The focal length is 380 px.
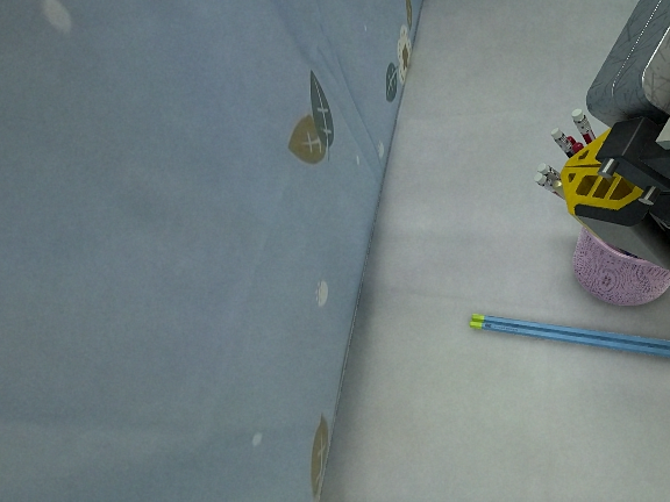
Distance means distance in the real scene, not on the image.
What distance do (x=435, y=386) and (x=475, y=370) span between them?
41mm

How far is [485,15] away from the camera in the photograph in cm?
57.2

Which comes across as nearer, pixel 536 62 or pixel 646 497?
pixel 646 497

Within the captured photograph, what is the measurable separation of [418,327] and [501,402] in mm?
105

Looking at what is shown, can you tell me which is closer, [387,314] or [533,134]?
[387,314]

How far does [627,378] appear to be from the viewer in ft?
0.961

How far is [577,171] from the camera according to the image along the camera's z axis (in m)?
0.184

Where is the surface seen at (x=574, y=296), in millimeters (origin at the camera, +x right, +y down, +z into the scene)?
(230, 44, 338)

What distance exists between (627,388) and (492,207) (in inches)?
8.51

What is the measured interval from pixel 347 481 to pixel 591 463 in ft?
0.680

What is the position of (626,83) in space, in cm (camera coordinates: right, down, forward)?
(8.0, -4.6, 9.5)

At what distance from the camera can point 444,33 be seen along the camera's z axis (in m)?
0.590

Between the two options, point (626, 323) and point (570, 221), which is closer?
point (626, 323)

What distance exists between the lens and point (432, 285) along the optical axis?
40.3 cm

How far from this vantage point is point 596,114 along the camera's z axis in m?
0.111

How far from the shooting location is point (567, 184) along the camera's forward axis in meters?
0.187

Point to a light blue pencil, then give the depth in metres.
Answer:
(587,331), 0.315 metres

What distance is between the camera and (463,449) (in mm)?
321
